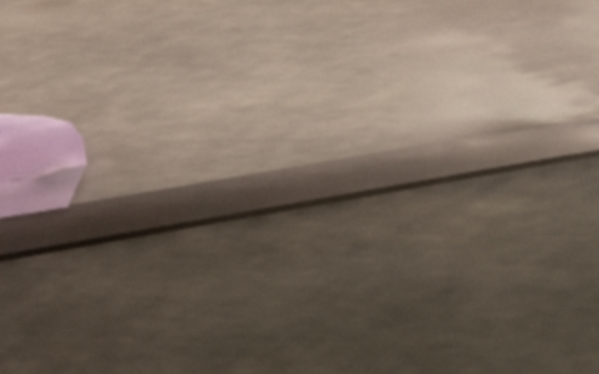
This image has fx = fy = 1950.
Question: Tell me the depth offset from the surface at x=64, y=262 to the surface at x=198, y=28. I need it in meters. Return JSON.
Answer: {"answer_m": 0.7}

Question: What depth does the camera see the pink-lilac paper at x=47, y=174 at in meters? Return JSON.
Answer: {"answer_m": 2.3}

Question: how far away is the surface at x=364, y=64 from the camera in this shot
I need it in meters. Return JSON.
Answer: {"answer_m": 2.6}

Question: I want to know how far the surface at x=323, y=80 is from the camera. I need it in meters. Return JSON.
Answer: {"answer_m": 2.6}

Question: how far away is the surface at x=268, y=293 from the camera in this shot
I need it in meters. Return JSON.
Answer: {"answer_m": 2.0}

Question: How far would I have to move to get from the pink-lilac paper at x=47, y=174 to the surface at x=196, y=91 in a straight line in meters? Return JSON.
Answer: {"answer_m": 0.4}

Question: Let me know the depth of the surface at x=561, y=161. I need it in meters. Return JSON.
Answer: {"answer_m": 2.3}

